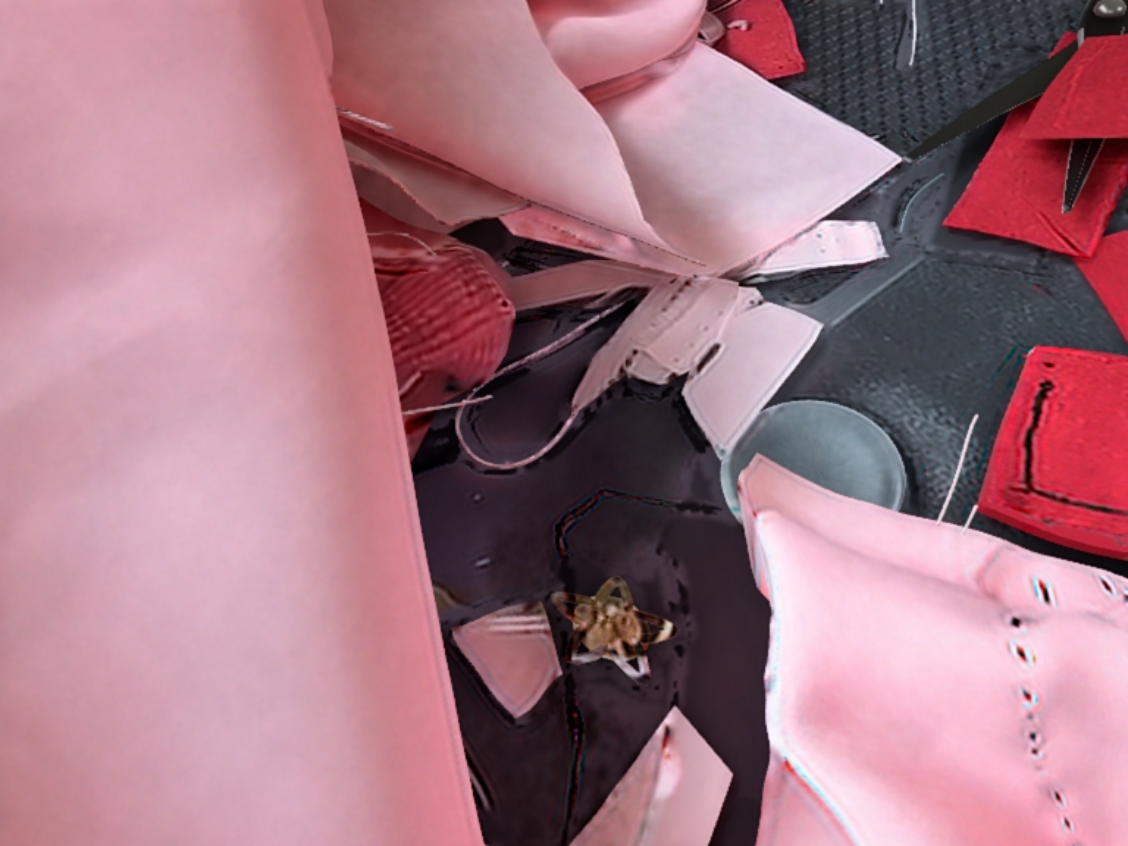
Question: Compare the depth of the small red scrap near (745, 41) and the pink scrap near (520, 660); which is closer to the camera?
Answer: The nearer one is the pink scrap.

Question: More than 30 millimetres wide: is that true of the pink scrap near (520, 660)? (yes/no)
Answer: No.

Question: How far is the pink scrap near (520, 660) away from the gold ornament near (619, 630) in mm?
Answer: 19 millimetres

